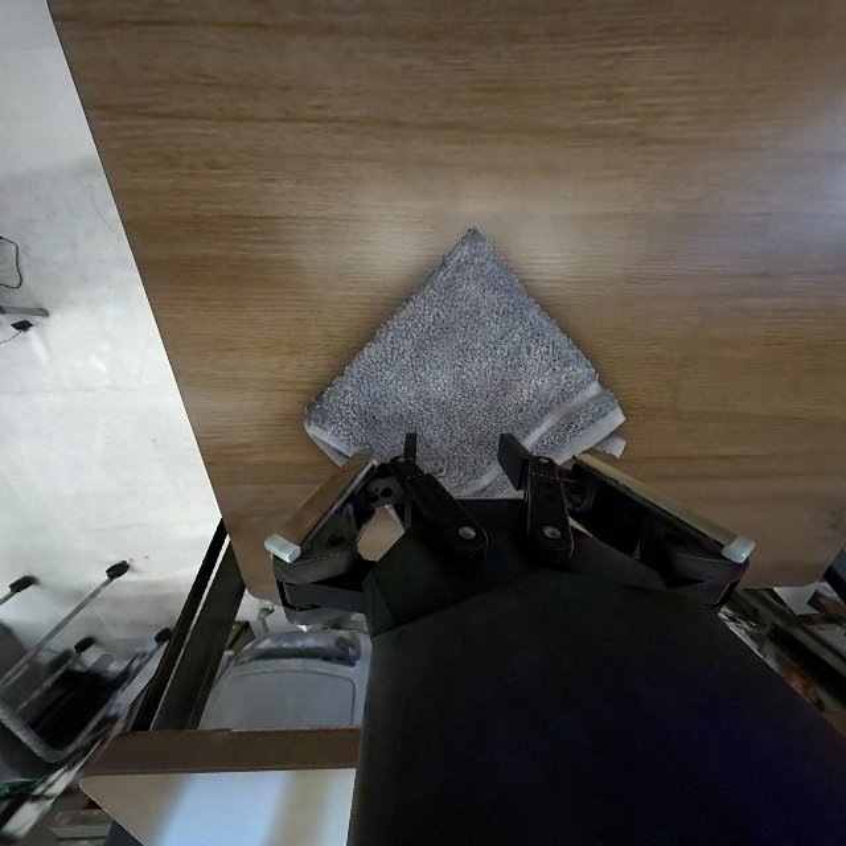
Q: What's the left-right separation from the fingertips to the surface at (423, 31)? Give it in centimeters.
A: left by 2.3 cm
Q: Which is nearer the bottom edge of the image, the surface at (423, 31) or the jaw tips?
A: the jaw tips
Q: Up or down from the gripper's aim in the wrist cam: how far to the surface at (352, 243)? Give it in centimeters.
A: up by 12.9 cm
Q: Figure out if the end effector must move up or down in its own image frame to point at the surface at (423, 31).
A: up
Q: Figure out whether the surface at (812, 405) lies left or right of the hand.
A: right
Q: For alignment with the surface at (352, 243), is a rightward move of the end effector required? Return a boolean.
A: false
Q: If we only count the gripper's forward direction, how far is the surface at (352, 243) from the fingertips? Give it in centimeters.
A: 4.0 cm
